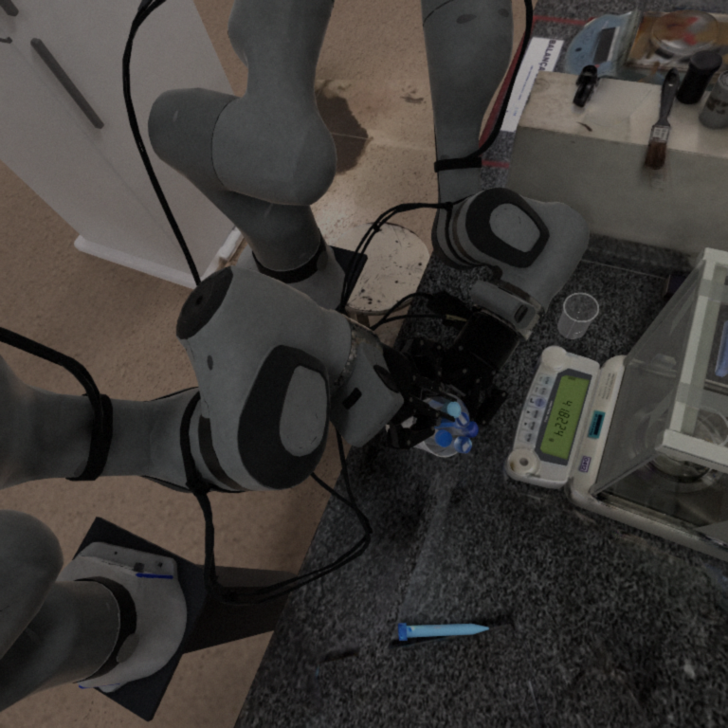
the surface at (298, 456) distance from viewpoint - 37.7cm
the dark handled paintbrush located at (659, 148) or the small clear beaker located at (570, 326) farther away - The small clear beaker
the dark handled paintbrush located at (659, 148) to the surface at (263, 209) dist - 53.3cm
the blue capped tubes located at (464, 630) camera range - 67.6cm
